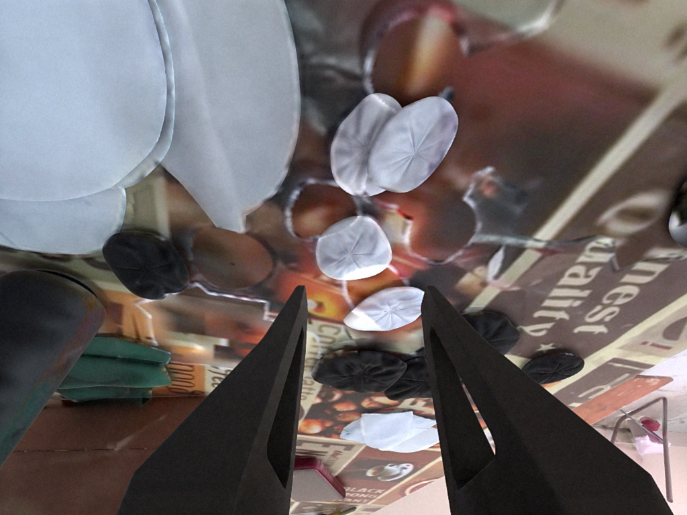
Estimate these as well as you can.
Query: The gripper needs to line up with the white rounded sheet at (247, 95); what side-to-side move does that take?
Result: Left by 3.9 cm
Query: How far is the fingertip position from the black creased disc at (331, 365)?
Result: 10.2 cm
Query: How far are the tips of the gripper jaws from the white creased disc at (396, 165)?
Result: 5.0 cm
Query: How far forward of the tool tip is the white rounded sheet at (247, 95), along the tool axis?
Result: 2.8 cm
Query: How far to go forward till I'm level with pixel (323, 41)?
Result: 3.1 cm
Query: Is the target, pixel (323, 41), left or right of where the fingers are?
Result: Left
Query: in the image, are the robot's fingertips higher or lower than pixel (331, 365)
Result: Higher
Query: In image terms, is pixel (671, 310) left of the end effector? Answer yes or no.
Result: No
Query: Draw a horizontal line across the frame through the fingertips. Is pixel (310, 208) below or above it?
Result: Above
